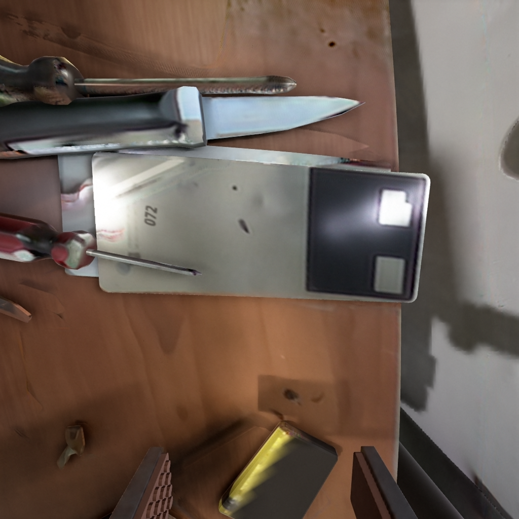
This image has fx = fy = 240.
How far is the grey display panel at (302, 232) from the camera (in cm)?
11.5
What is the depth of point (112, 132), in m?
0.096
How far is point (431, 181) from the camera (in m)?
0.374
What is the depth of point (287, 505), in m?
0.134
